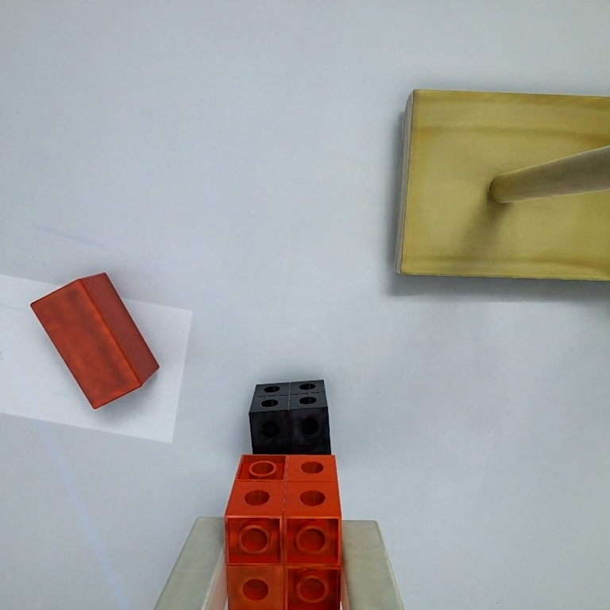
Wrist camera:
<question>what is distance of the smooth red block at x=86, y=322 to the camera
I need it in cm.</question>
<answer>The depth is 21.2 cm.</answer>
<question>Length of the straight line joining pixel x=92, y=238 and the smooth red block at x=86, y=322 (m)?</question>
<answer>Best guess: 0.049 m.</answer>
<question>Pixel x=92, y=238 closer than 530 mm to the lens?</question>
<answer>Yes.</answer>
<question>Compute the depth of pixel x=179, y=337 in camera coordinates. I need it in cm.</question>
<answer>I'd say 24.4 cm.</answer>
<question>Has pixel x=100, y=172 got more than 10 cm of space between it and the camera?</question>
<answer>Yes.</answer>
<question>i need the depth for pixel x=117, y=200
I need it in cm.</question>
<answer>About 23.0 cm from the camera.</answer>
